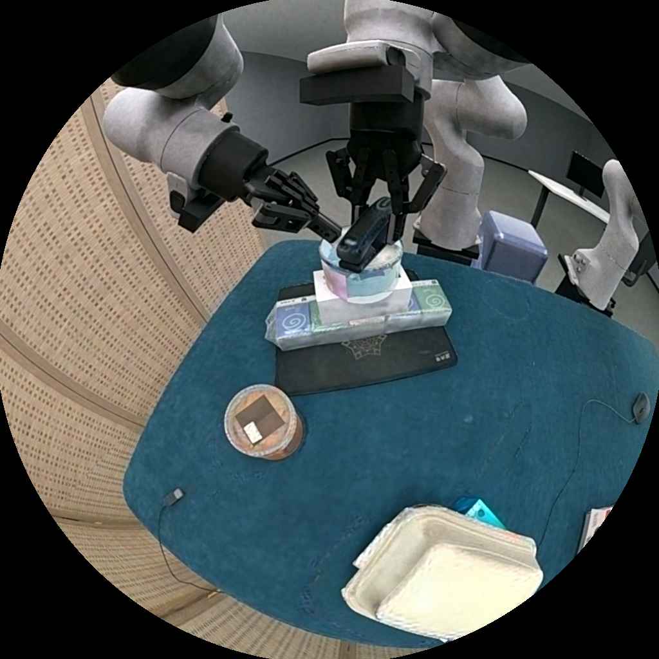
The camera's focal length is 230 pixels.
[request] What is the direct line distance between point column 418, row 278 and the round tub located at column 352, row 286? In cm, please. Round it.
[reply] About 23 cm.
[request] Judging from the image, how far is the beige lidded food container located at column 403, row 573 from the black stapler located at column 369, row 239? In cm, please. Round it.
[reply] About 30 cm.
[request] Does the black stapler located at column 369, row 239 lie farther from the camera than the beige lidded food container located at column 403, row 573?
[reply] Yes.
[request] Distance between point column 463, row 509 and point column 127, row 295 please
In cm, please. Round it.
[reply] About 87 cm.
[request] depth from camera for the round tub located at column 352, row 286
In cm, please. Round it.
[reply] About 26 cm.
[request] So how far away from us is point column 355, row 193 in this picture? In cm, please. Round it.
[reply] About 22 cm.
[request] Which one is less deep in the scene, point column 127, row 295 or point column 418, row 278?
[reply] Point column 418, row 278.
[request] Depth-wise, which is further back, point column 421, row 520 or point column 118, row 224?
[reply] Point column 118, row 224.
